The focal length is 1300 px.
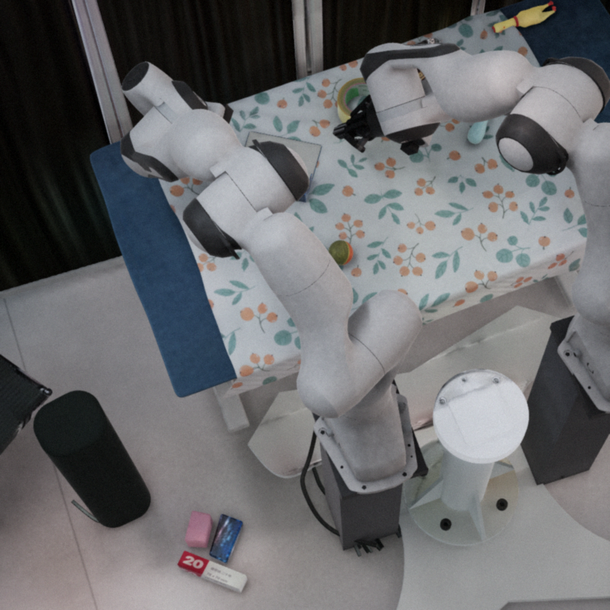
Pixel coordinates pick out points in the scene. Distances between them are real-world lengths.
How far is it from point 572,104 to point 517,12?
2.952 feet

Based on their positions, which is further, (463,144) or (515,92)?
(463,144)

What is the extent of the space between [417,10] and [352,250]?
2.891 ft

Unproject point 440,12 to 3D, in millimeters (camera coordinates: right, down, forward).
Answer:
(342, -736, 3283)

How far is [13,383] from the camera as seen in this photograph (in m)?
2.886

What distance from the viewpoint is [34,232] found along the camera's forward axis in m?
3.180

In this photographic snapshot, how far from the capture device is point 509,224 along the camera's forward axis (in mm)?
2668

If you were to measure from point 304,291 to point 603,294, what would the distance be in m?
0.511

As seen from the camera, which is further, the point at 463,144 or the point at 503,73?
the point at 463,144

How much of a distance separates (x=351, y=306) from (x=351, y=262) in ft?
1.818

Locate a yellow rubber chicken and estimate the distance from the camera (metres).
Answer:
(527, 16), 2.833 metres

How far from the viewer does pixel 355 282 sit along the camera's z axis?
8.629 feet

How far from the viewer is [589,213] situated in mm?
2117

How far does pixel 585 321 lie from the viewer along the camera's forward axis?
95.68 inches

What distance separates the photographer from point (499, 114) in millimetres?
2133

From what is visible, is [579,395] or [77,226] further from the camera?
[77,226]

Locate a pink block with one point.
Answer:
[203,525]

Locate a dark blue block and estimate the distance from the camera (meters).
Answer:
(221, 540), 3.166 meters

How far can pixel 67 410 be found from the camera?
8.810 ft

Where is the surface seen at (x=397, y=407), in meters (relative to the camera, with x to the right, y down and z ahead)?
(0.172, 0.191, 2.417)

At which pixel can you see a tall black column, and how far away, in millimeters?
[96,479], 2846 millimeters
